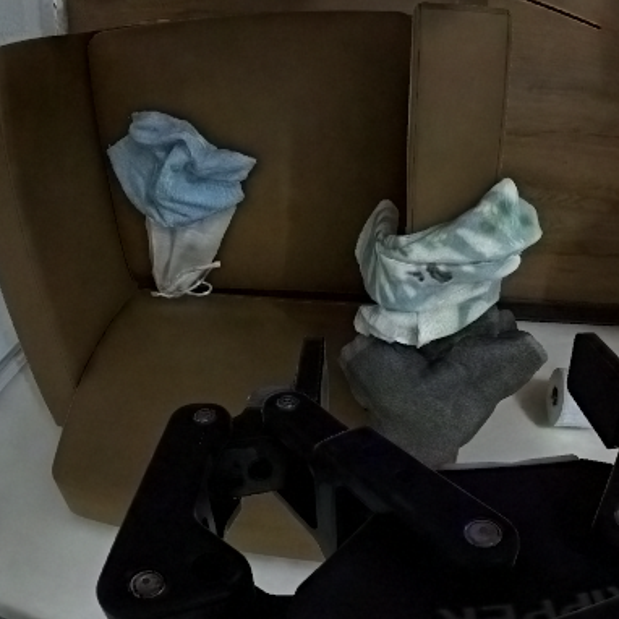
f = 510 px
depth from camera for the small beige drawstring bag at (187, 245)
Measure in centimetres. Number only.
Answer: 86.4
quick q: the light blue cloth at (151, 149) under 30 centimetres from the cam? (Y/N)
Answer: N
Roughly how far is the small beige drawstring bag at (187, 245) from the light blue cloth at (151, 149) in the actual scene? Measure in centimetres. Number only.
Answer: 17.6
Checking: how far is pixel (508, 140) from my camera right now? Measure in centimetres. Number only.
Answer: 114.5
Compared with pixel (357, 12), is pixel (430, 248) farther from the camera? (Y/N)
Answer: N
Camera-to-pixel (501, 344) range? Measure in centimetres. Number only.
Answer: 58.8
